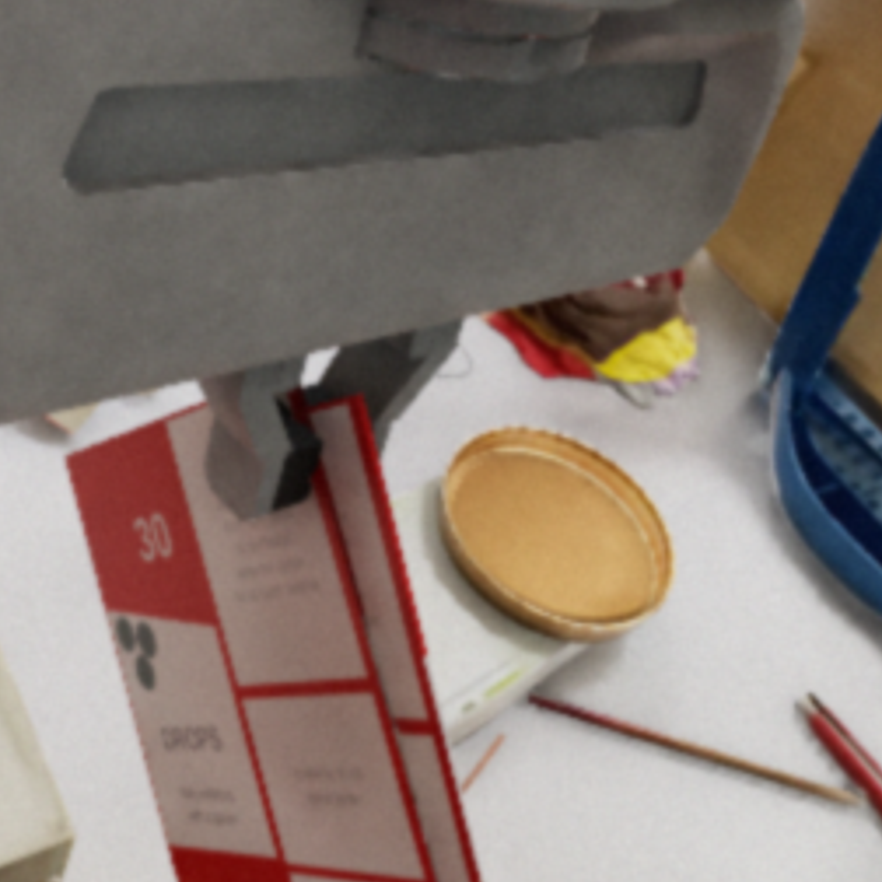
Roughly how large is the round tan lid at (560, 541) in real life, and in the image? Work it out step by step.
Physical size ≈ 14.5 cm
Opposite edges: (462, 443), (641, 622)
Size in pixels = sqrt((641 - 462)^2 + (622 - 443)^2) = 253 px
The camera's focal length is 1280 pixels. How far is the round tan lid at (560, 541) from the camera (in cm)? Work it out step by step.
Depth = focal length * physical size / size in pixels = 1280 * 14.5 / 253 = 73.4 cm
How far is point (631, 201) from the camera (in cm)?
26.7
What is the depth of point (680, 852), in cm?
64.5
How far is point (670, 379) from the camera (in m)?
0.953
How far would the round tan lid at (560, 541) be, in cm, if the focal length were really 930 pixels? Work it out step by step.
Depth = focal length * physical size / size in pixels = 930 * 14.5 / 253 = 53.3 cm
